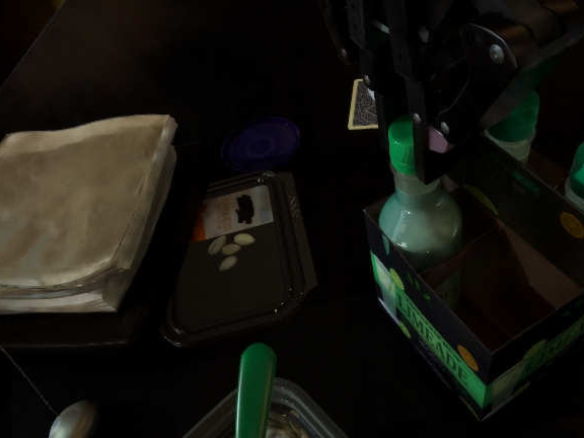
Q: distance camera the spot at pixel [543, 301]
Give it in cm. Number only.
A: 26.8
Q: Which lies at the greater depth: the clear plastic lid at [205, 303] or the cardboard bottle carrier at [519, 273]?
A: clear plastic lid
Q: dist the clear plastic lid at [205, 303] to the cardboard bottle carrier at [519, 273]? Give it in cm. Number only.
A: 25.0
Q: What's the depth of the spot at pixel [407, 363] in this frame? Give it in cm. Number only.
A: 34.7
